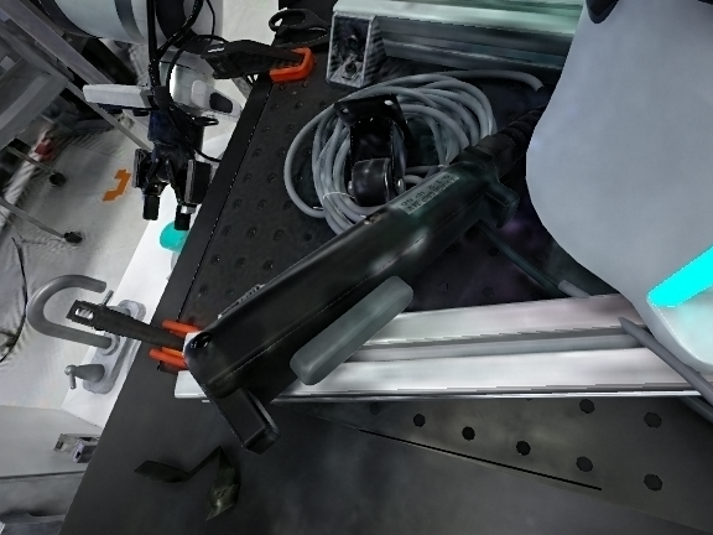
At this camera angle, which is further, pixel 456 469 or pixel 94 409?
pixel 94 409

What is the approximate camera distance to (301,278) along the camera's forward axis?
6.61 inches

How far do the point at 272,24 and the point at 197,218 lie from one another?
0.239 m

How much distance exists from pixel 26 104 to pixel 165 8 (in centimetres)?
115.1

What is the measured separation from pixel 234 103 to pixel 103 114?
1.106 meters

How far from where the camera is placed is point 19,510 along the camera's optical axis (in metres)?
0.348

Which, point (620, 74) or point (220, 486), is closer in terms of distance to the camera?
point (620, 74)

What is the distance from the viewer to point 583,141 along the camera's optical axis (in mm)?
136

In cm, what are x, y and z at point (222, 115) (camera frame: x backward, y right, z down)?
(-56.0, -19.7, -22.2)

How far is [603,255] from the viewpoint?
15.2cm

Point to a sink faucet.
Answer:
(51, 285)

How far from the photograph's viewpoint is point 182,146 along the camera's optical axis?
0.541 metres

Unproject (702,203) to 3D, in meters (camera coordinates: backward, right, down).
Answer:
(-0.104, 0.092, -0.017)

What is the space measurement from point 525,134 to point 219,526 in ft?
0.955

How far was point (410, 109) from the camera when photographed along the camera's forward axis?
25.9 centimetres

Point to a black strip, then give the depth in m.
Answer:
(154, 468), 0.242 m

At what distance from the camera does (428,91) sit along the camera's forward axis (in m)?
0.268

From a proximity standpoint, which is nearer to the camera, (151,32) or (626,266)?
(626,266)

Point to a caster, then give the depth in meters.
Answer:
(379, 118), 0.236 meters

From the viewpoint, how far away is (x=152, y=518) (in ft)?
0.804

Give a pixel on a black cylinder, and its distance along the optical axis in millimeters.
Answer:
[311,306], 159 millimeters
